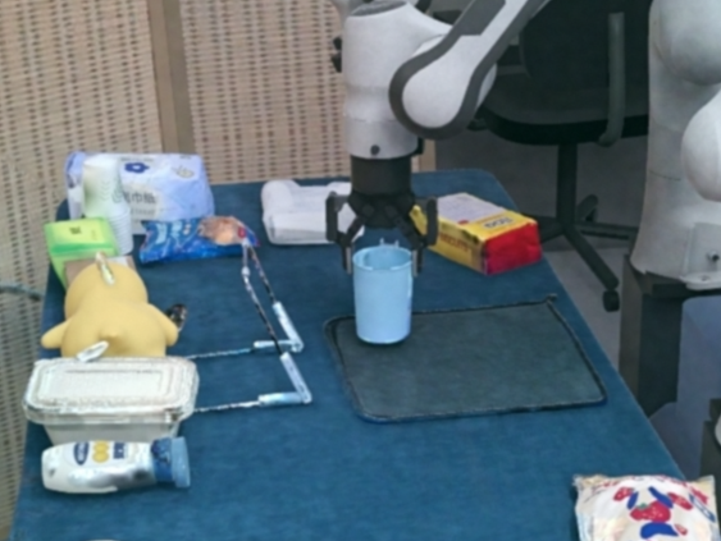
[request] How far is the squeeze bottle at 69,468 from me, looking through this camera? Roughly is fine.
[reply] 1.6 m
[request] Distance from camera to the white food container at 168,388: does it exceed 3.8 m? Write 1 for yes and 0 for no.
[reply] 0
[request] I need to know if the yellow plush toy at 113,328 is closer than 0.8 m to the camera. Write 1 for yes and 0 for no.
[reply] 0
